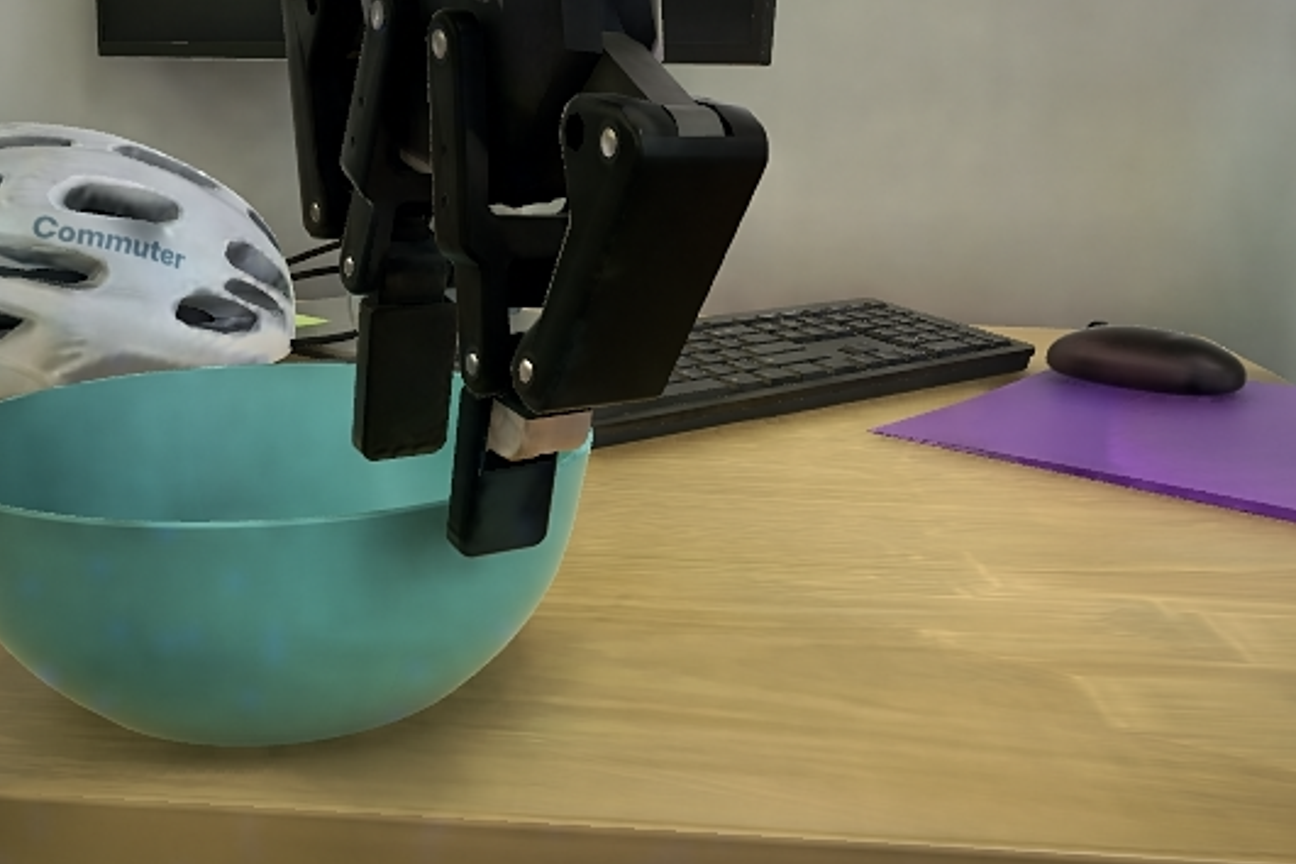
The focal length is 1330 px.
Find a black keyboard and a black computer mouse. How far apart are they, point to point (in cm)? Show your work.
Black keyboard: at (718, 367), depth: about 69.3 cm
Black computer mouse: at (1104, 355), depth: about 73.8 cm
Difference in the image plane: about 21.6 cm
Depth difference = 73.8 - 69.3 = 4.5 cm
Total distance = sqrt(difference in the image plane^2 + depth difference^2) = sqrt(21.6^2 + 4.5^2) = 22.1 cm
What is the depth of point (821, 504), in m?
0.54
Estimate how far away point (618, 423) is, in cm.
60.5
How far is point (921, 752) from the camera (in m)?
0.34
